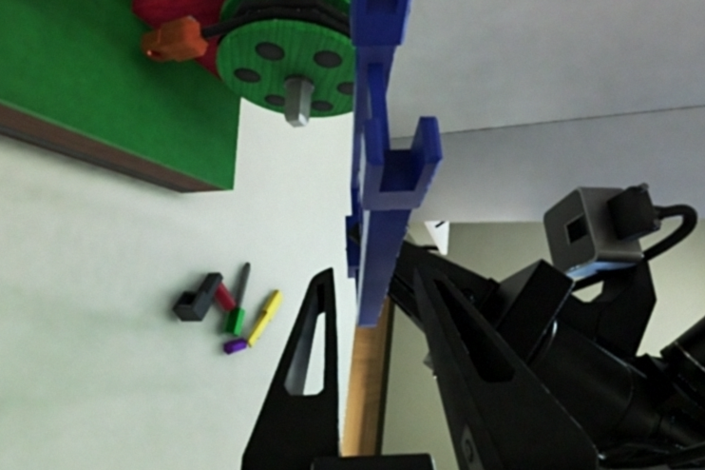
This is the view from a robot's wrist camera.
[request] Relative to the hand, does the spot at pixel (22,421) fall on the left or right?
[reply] Left
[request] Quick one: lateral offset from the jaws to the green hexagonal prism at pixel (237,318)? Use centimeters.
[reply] 10.1 cm to the left
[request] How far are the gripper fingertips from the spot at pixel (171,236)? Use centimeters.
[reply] Around 21.5 cm
